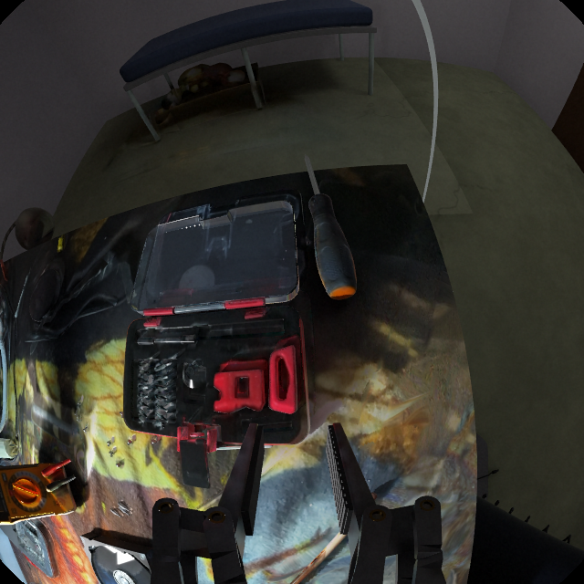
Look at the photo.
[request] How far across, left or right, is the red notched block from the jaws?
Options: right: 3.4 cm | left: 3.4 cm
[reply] left: 3.4 cm
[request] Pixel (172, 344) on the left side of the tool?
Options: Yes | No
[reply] Yes
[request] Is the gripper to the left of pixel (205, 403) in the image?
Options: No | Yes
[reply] No
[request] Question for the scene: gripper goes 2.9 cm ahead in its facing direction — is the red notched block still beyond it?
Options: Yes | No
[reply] Yes
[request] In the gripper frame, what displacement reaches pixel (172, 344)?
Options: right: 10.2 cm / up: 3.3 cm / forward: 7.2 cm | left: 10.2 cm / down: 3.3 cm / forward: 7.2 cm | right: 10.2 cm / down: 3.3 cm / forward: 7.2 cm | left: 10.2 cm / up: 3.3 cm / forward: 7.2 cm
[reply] left: 10.2 cm / up: 3.3 cm / forward: 7.2 cm
